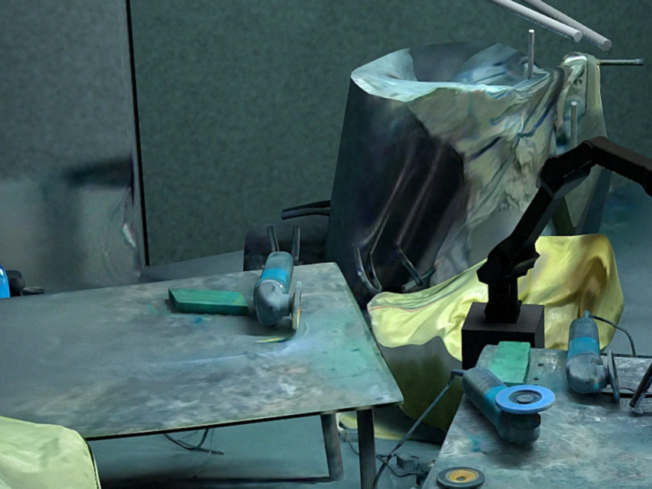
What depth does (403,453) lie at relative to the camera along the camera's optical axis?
188.78 inches

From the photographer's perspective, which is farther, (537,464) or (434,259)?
(434,259)

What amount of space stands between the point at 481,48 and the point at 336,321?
3.070 feet

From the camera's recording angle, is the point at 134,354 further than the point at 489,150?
No

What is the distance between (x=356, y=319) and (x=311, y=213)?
0.934 metres

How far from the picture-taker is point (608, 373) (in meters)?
4.176

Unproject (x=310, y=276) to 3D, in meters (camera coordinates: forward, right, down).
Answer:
(4.604, -0.029, 0.063)

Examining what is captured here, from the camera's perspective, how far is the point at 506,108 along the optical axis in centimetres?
493.6

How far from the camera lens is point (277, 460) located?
190.23 inches

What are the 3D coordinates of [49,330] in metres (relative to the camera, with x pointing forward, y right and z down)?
(4.424, -0.513, 0.159)

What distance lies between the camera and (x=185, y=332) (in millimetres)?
4400

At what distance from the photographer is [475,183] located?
16.605 ft

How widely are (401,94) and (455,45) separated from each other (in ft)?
0.795

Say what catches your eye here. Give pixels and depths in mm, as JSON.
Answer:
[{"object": "angle grinder", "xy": [579, 370], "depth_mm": 4188}, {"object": "yellow centred grinding disc", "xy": [475, 480], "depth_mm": 3874}, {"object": "green block", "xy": [235, 308], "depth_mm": 4450}]

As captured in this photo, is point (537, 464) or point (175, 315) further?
point (175, 315)

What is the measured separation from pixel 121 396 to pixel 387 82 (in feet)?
3.782

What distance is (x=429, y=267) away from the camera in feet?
17.226

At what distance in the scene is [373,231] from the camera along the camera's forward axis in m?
5.195
